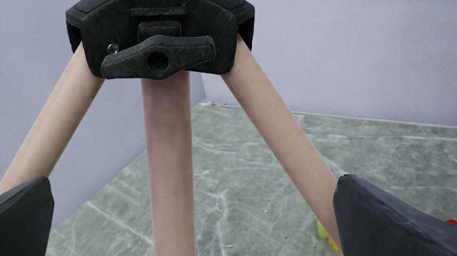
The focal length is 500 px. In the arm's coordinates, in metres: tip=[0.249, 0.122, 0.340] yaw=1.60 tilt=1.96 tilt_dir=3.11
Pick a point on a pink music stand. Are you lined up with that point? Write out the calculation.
Pink music stand: pixel (137, 33)
Where the gripper would land, going straight down: below the image
Offset right in the image: about -0.013 m
Offset up in the image: about 0.043 m
Image right, in the arm's axes = (cos(yaw), sin(yaw)) = (cos(1.60), sin(1.60)) = (-0.029, 1.000)
Image up, in the arm's axes = (-sin(yaw), cos(yaw)) = (-1.000, -0.029)
Move = offset right * image right + offset up * image up = -0.013 * (-0.029, 1.000) + 0.043 * (-1.000, -0.029) = (-0.043, -0.014) m
Target = tip + move = (0.249, 0.122) + (-0.043, -0.014) = (0.206, 0.108) m
Distance to move = sqrt((-0.043)^2 + (-0.014)^2) = 0.045 m
Lined up (within 0.02 m)? 0.045 >= 0.02, so no
